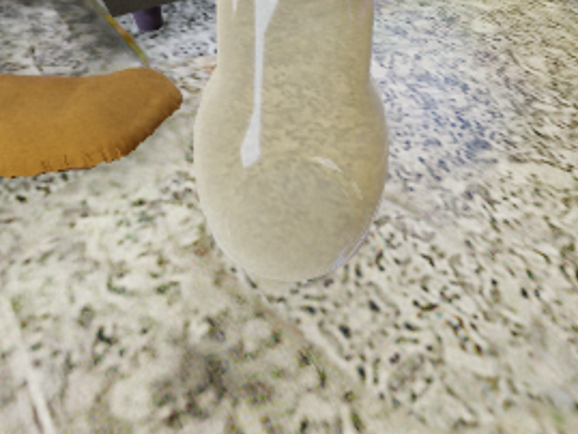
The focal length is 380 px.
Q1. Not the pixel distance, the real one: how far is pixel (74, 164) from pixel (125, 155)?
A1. 2.8 centimeters.

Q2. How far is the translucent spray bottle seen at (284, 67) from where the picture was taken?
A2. 11.1 centimeters.

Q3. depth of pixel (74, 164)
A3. 23.5 centimeters.

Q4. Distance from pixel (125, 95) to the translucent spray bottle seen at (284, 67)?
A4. 17.4 centimeters.

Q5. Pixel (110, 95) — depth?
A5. 24.3 centimeters.

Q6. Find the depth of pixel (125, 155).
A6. 24.3 centimeters.

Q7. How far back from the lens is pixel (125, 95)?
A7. 24.6 centimeters.

